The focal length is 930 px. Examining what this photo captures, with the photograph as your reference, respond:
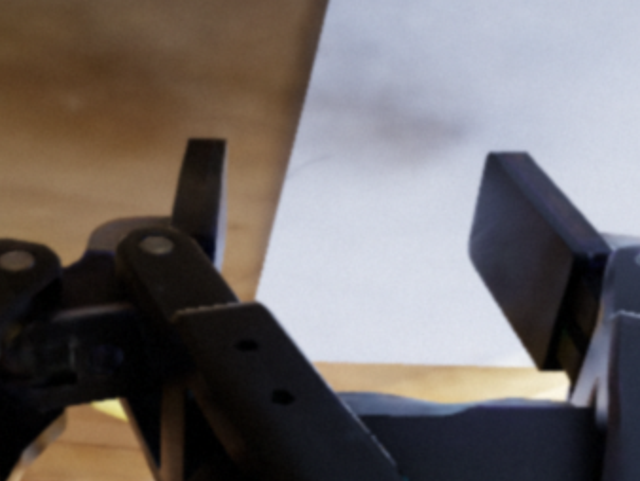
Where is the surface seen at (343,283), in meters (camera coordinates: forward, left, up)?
(0.241, -0.006, -0.011)

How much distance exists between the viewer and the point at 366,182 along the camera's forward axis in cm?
19.3

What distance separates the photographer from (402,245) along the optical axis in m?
0.221

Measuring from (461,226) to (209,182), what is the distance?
0.082m

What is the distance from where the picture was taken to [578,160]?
18.9cm

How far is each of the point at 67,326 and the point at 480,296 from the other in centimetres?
15.6

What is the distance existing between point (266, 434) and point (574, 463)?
33 mm

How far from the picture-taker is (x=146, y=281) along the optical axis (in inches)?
4.44

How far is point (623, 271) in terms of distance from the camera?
12.7 cm

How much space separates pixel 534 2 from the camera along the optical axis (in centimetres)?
14.6

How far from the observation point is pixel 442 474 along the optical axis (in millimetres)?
94

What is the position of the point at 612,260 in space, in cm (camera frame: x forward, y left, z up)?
(13.0, -3.9, -0.3)

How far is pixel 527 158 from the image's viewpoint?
0.547ft

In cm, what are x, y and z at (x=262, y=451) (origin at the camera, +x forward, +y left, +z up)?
(8.3, 0.5, -1.9)

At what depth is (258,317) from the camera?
0.334 ft

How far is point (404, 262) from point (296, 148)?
0.063 meters

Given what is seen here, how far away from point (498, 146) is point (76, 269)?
3.61 inches
